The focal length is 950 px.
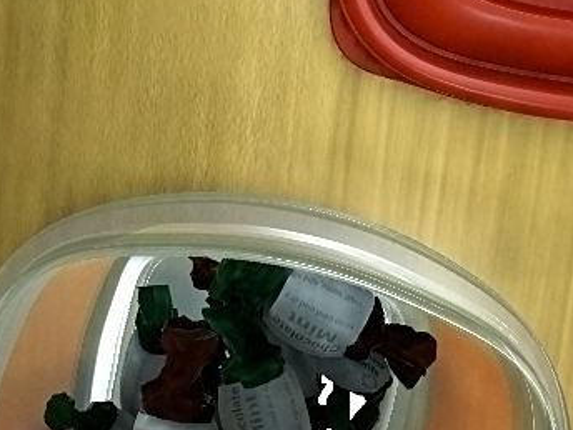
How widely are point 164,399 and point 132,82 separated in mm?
88

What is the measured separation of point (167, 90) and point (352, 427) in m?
0.093

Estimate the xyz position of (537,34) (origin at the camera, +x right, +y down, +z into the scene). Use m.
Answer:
(0.056, -0.040, 0.215)

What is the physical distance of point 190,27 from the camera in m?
0.224

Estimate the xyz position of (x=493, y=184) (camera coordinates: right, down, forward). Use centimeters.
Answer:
(5.0, -0.8, 23.3)

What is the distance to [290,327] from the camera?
0.707 ft

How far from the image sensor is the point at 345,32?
8.71 inches

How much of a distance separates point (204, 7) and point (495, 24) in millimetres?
67

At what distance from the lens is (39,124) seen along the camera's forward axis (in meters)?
0.231

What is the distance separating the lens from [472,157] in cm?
23.1

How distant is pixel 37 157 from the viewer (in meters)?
0.233

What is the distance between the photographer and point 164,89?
22.8 centimetres

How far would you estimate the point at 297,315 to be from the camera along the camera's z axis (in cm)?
21.4
